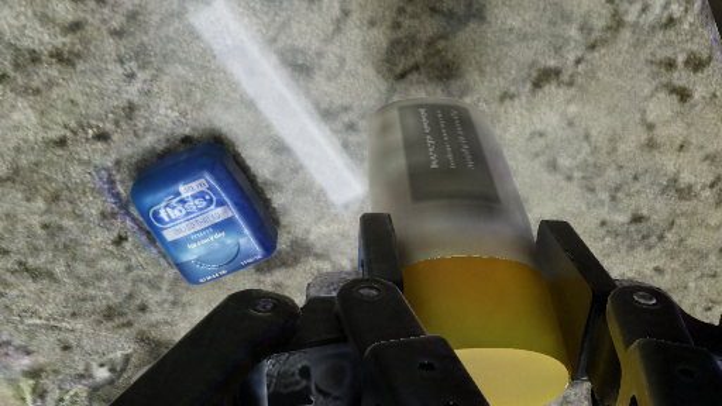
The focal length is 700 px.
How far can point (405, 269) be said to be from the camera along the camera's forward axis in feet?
0.522

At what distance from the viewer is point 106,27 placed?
244 mm

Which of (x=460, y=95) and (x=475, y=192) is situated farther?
(x=460, y=95)

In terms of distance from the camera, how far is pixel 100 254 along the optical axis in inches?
11.59

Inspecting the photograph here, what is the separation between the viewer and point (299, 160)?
275 millimetres

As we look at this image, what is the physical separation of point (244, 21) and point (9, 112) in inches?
3.75

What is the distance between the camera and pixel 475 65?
10.12 inches

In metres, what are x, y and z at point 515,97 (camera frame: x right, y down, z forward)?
(0.058, -0.040, 0.265)

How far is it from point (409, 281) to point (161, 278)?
177mm

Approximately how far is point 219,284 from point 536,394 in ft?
0.620

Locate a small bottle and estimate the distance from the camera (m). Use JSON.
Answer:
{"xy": [429, 147], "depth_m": 0.200}

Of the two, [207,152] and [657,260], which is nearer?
[207,152]

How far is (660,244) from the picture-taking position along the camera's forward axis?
30.4cm

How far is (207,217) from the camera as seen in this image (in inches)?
10.43

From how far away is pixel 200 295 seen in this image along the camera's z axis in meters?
0.308

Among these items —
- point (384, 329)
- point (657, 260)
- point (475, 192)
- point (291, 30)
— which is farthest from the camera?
point (657, 260)

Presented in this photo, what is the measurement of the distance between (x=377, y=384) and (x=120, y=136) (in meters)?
0.199

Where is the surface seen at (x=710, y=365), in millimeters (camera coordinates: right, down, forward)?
(50, 23, 101)

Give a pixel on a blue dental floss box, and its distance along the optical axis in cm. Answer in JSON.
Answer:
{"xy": [188, 223], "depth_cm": 26.6}
